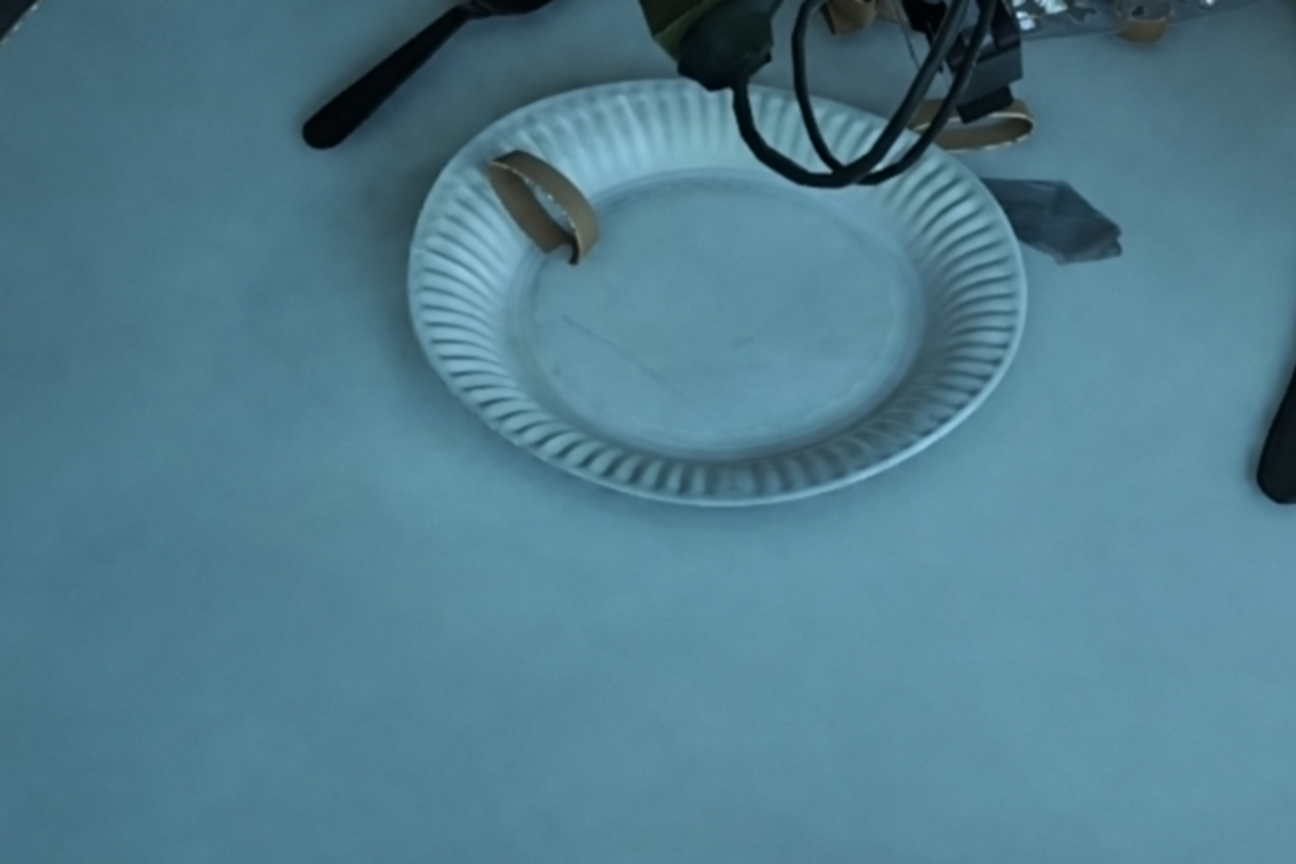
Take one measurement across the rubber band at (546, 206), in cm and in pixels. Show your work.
Actual span ≈ 4.7 cm
Edge pixels: (498, 158), (589, 248)
Span in pixels = √((589 − 498)² + (248 − 158)²) = 128 px
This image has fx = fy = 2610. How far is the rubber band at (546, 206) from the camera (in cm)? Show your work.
Distance = focal length × actual span ÷ span in pixels = 2610 × 4.7 ÷ 128 = 95.8 cm
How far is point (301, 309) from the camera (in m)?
0.94
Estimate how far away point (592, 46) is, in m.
1.06
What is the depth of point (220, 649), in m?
0.82
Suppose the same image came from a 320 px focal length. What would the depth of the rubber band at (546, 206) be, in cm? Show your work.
Distance = focal length × actual span ÷ span in pixels = 320 × 4.7 ÷ 128 = 11.8 cm
